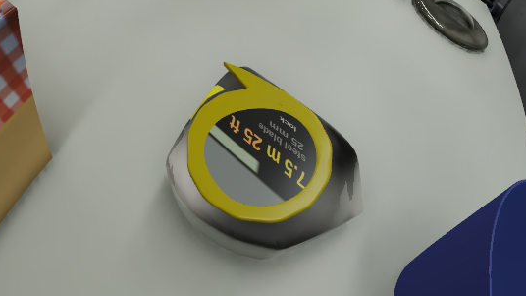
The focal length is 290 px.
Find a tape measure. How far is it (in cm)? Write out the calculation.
Location: (283, 162)
Endpoints: (186, 123), (336, 228)
Apparent span = √((336 − 186)² + (228 − 123)²) = 183 px
Real span ≈ 7.1 cm
Depth = focal length × real span ÷ apparent span = 290 × 7.1 ÷ 183 = 11.3 cm
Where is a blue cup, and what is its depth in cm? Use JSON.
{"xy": [506, 252], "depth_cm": 10.6}
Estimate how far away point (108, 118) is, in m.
0.155
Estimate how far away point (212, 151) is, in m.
0.107
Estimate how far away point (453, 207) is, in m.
0.160
